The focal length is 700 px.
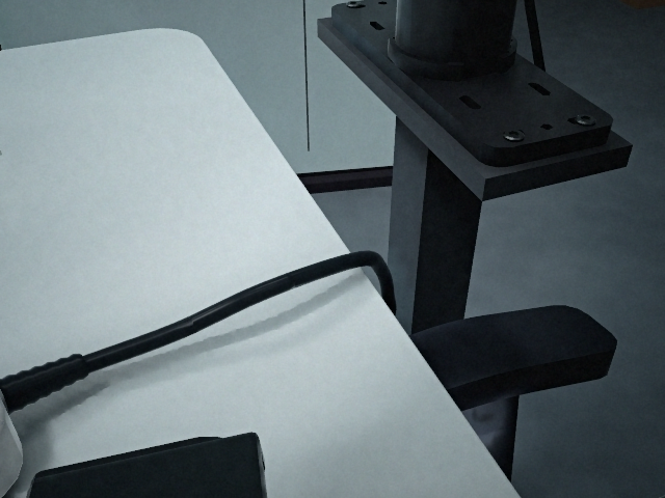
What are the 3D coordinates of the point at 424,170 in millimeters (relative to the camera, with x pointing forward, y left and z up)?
(405, -53, 45)

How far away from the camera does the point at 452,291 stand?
47.4 cm

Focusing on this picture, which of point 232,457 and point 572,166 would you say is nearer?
point 232,457

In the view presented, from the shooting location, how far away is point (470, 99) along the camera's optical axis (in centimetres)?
34.6

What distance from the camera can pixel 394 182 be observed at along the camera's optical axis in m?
0.450

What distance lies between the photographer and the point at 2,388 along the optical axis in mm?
202

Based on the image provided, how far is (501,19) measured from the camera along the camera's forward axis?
1.151 ft

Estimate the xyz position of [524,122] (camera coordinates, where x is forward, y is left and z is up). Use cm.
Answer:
(32.5, -8.9, 5.9)

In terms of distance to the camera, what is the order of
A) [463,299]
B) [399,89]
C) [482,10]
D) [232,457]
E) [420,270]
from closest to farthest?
1. [232,457]
2. [482,10]
3. [399,89]
4. [420,270]
5. [463,299]

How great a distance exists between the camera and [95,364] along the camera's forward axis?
8.60 inches

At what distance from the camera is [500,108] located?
1.105 ft

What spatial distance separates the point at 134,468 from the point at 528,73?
0.348m

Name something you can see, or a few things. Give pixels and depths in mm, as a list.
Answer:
- black glue gun cord (182,325): 226 mm

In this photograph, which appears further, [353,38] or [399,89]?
[353,38]

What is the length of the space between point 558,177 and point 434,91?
76 millimetres

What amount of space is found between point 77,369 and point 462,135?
199mm

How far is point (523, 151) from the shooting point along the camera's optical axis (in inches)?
12.27

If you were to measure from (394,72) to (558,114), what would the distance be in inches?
3.69
